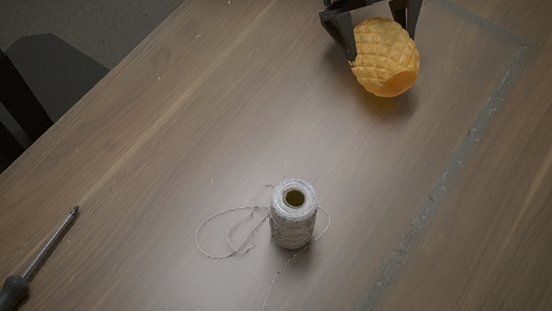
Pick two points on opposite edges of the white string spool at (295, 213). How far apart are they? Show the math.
Physical span ≈ 5.3 cm
Endpoints: (268, 210), (316, 217)
Span in the image = sqrt((316 - 268)^2 + (217 - 210)^2) = 49 px
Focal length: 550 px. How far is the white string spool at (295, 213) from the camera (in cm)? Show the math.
Distance from the camera = focal length * physical span / span in the image = 550 * 5.3 / 49 = 59.5 cm
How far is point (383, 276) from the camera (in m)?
0.64
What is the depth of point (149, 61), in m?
0.78
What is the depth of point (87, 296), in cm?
62.8
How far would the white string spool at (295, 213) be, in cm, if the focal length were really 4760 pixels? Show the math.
Distance from the camera = focal length * physical span / span in the image = 4760 * 5.3 / 49 = 514.9 cm
